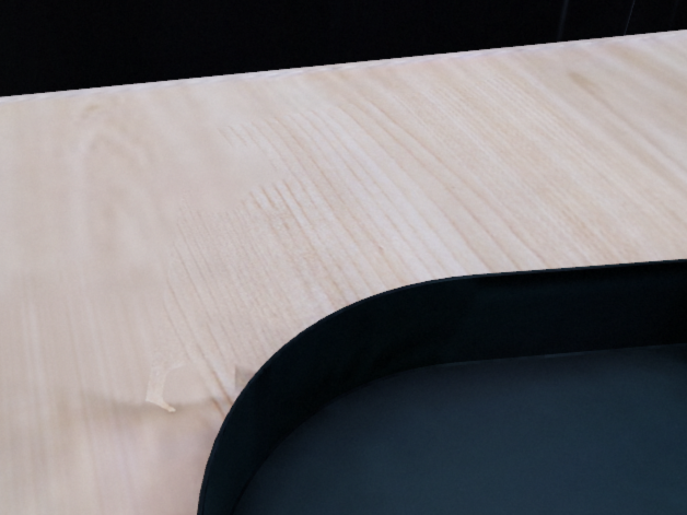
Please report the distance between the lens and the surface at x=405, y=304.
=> 20.1 cm.
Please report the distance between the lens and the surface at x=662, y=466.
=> 19.9 cm.
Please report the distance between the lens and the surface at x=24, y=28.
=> 124.9 cm.
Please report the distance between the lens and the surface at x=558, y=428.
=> 20.6 cm.
